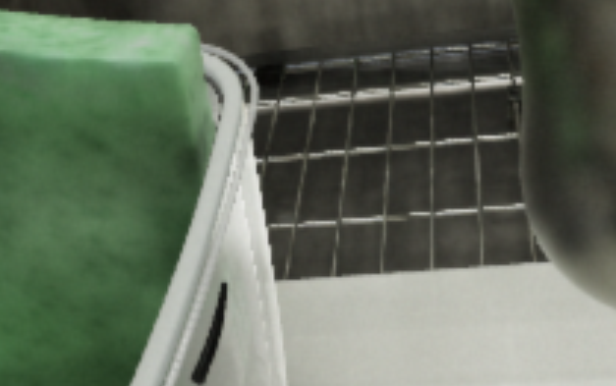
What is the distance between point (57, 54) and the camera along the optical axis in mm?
109

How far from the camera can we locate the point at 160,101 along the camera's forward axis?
110mm

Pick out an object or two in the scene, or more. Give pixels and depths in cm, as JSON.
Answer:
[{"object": "sink bottom grid", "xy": [275, 72], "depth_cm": 61.5}]

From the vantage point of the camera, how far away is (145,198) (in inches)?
4.70

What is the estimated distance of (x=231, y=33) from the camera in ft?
2.018

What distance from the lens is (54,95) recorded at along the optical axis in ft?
0.365
